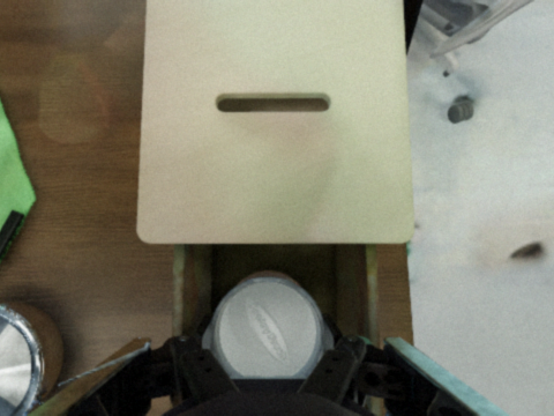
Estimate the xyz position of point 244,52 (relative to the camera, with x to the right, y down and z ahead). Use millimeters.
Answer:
(-19, -88, 168)

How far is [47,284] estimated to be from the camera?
25.6cm

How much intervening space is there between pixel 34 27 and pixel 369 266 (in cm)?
37.0

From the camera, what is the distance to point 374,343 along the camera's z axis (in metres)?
0.165

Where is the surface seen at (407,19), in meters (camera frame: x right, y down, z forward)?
(0.113, -0.162, 0.259)

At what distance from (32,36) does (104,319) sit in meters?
0.275

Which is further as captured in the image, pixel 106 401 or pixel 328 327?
pixel 328 327

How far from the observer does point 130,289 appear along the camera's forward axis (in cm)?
25.7

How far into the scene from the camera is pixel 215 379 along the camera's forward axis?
0.096 m

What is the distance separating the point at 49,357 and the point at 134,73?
25.3cm

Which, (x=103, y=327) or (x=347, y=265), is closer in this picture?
(x=347, y=265)

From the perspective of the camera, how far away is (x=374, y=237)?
159 mm

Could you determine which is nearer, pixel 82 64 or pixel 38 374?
pixel 38 374

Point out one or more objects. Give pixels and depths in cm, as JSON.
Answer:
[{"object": "pot", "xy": [53, 357], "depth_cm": 23.5}]

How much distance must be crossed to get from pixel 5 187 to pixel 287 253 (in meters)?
0.260

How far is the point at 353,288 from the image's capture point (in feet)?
0.640

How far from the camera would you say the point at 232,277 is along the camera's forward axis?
245 millimetres

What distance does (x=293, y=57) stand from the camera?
6.62 inches
